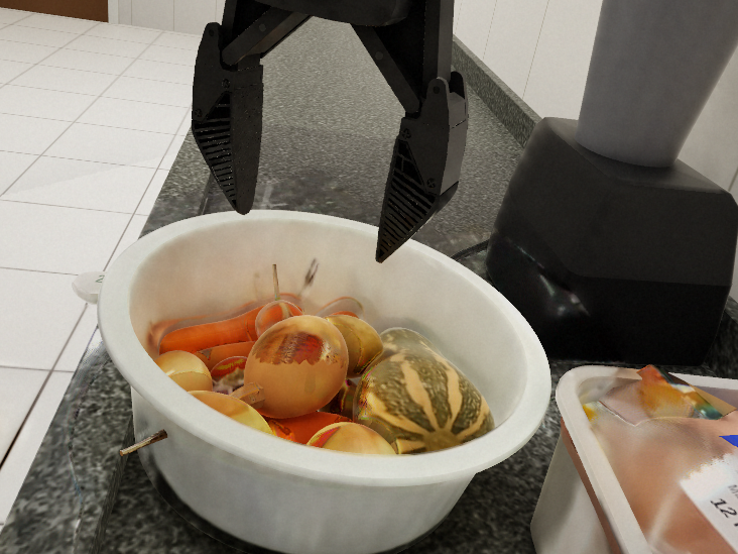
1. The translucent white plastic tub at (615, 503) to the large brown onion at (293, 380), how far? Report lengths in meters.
0.175
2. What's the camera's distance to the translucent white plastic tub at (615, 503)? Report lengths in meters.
0.287
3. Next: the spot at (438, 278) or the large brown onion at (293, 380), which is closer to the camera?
large brown onion at (293, 380)
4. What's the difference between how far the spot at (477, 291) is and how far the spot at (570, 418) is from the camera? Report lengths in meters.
0.128
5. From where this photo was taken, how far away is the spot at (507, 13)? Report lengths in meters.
1.311
